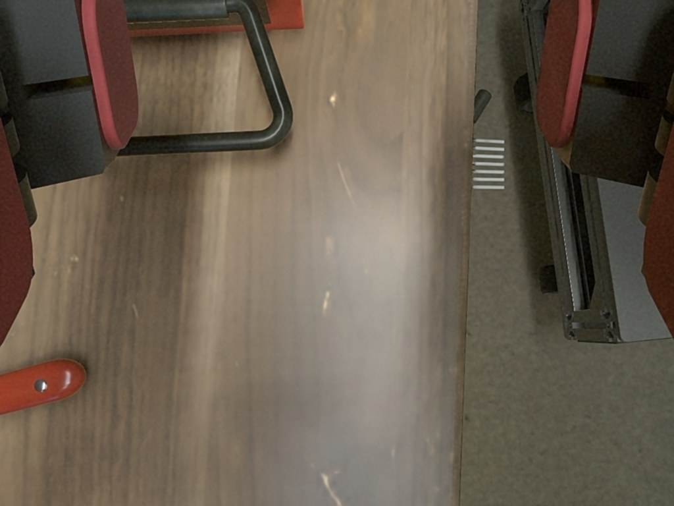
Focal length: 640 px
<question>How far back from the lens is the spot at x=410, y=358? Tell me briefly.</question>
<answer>From the lens, the spot at x=410, y=358 is about 28.4 cm away.</answer>
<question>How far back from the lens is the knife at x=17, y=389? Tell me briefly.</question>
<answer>From the lens, the knife at x=17, y=389 is about 27.0 cm away.</answer>
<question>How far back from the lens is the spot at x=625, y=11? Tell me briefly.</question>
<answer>From the lens, the spot at x=625, y=11 is about 11.8 cm away.</answer>
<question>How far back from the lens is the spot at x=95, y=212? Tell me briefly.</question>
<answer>From the lens, the spot at x=95, y=212 is about 29.1 cm away.</answer>
